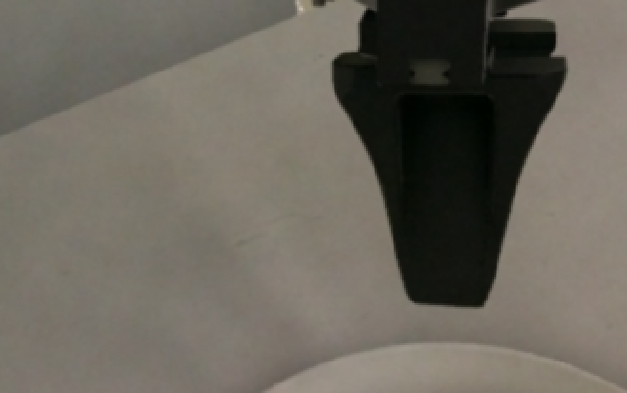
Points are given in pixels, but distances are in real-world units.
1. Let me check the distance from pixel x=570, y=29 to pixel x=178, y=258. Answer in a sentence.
The Euclidean distance from pixel x=570, y=29 to pixel x=178, y=258 measures 24.0cm.
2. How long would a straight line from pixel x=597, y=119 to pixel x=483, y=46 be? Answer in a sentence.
A string stretched from pixel x=597, y=119 to pixel x=483, y=46 would measure 24.4cm.
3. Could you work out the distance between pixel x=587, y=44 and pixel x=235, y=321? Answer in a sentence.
As the crow flies, pixel x=587, y=44 to pixel x=235, y=321 is 23.6cm.
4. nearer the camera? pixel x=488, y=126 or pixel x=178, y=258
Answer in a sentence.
Comparing pixel x=488, y=126 and pixel x=178, y=258, the smaller distance from the camera belongs to pixel x=488, y=126.
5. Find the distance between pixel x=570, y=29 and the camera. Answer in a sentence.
As far as I can tell, pixel x=570, y=29 is 42.8cm from the camera.
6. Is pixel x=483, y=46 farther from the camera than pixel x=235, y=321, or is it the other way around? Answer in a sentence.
When pixel x=483, y=46 and pixel x=235, y=321 are compared by camera distance, the farther is pixel x=235, y=321.
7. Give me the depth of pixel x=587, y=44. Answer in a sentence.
Seen from the camera, pixel x=587, y=44 lies at a depth of 41.6cm.
